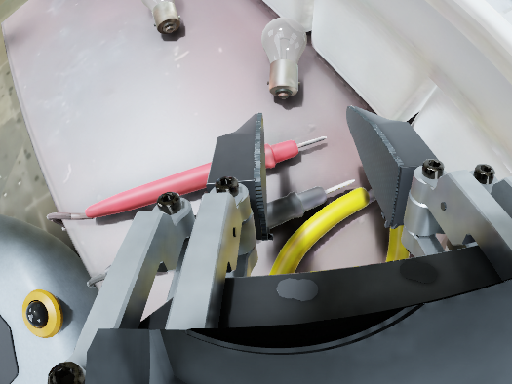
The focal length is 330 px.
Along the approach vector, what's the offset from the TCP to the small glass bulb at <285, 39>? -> about 2 inches
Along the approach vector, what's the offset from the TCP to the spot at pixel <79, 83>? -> about 2 inches
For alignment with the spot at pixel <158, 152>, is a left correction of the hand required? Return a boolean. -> true
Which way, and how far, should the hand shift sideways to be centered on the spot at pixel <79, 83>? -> 5 inches left
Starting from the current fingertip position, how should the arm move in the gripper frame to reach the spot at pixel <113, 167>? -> 4 inches left, 1 inch down, 1 inch forward
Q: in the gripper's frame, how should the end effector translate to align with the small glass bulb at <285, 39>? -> 0 inches left, 1 inch up
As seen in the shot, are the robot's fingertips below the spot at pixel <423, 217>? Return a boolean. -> false
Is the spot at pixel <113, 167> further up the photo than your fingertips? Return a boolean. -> false
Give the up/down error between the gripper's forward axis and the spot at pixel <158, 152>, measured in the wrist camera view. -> 1 inch down
